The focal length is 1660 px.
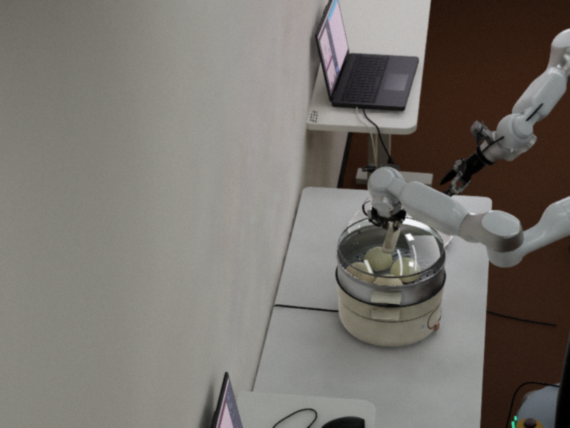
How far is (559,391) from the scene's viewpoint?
470.9cm

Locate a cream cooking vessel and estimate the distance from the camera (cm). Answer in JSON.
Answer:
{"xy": [349, 302], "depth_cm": 449.4}

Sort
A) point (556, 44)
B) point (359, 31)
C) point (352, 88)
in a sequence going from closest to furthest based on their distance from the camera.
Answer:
point (556, 44), point (352, 88), point (359, 31)

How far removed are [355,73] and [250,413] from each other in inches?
70.25

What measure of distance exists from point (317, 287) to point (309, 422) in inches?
33.46

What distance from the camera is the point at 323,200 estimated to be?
16.852 ft

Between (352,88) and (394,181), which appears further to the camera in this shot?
(352,88)

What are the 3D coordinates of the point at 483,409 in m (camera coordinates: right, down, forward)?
(0.650, 0.640, 5.442)

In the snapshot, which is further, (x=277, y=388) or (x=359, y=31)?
(x=359, y=31)

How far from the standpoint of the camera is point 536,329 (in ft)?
18.999

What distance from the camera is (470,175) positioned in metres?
4.603

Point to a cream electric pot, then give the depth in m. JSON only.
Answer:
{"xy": [430, 320], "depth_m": 4.525}

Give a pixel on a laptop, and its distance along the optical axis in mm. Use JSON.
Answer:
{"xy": [387, 74], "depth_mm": 5458}

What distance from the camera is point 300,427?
12.951ft

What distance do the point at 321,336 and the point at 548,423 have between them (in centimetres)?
78.4

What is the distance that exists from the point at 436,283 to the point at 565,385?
515 millimetres

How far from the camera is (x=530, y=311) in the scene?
5876 mm

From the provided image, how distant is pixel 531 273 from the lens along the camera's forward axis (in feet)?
19.910

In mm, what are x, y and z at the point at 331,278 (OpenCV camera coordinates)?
(134, 185, 4797)

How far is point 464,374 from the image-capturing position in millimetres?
4427
